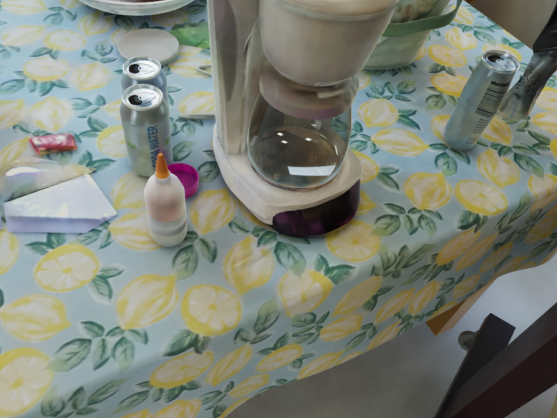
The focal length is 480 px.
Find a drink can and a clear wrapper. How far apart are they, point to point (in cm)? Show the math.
Drink can: pixel (487, 91), depth ≈ 70.6 cm
Clear wrapper: pixel (13, 178), depth ≈ 69.0 cm
Difference in the image plane ≈ 70.0 cm
Depth difference = 70.6 − 69.0 = 1.6 cm
Straight-line distance = √(difference in the image plane² + depth difference²) = √(70.0² + 1.6²) = 70.0 cm
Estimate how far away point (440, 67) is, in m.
0.943
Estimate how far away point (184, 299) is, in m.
0.598
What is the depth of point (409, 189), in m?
0.739
